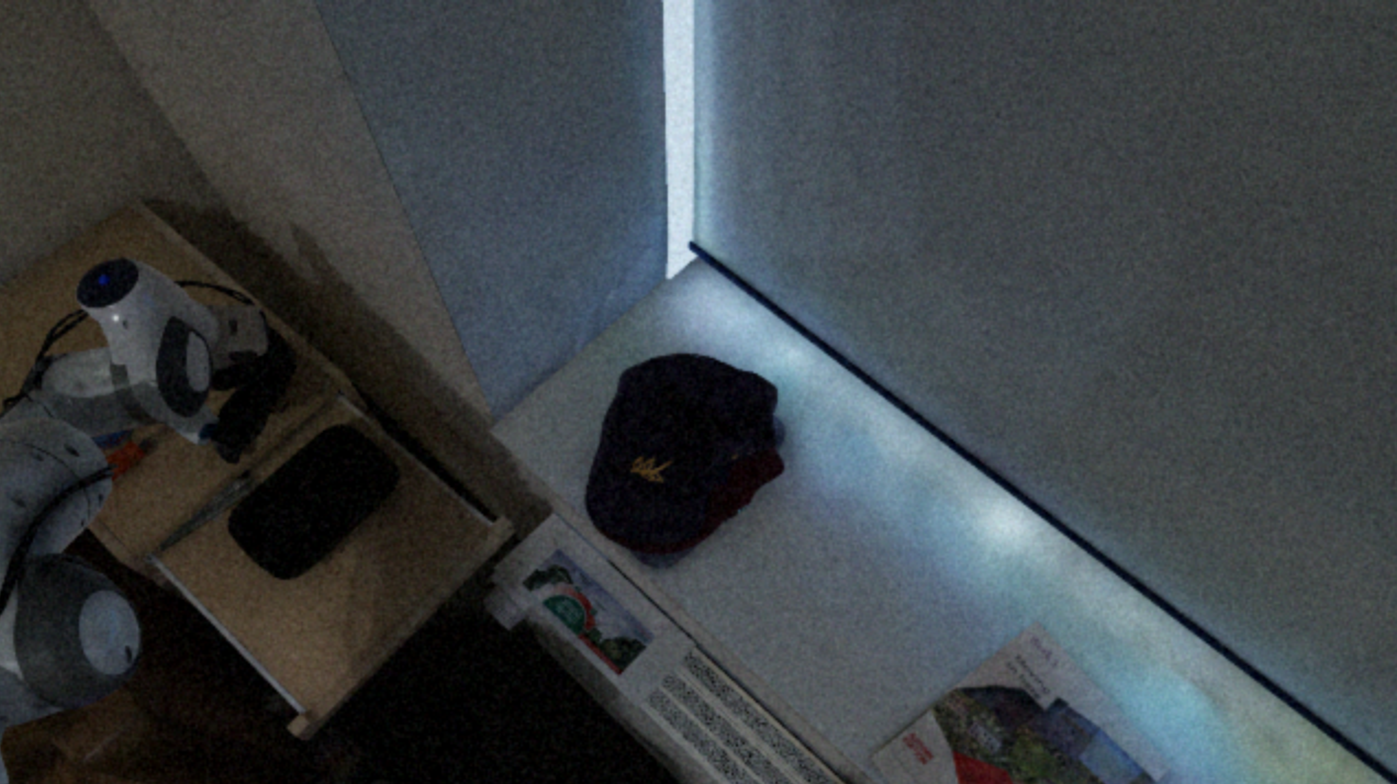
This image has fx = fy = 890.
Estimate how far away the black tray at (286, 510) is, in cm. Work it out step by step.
Actual size ≈ 22.5 cm
Edges: (250, 559), (374, 443)
Size in pixels = √((374 − 250)² + (559 − 443)²) = 170 px
Depth = focal length × actual size ÷ size in pixels = 890 × 22.5 ÷ 170 = 117.8 cm
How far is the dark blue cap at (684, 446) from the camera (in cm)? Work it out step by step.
Actual size ≈ 24.3 cm
Edges: (653, 542), (714, 358)
Size in pixels = √((714 − 653)² + (542 − 358)²) = 194 px
Depth = focal length × actual size ÷ size in pixels = 890 × 24.3 ÷ 194 = 111.5 cm
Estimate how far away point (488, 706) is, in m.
1.856
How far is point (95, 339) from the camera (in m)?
1.368
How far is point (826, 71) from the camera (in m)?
0.895
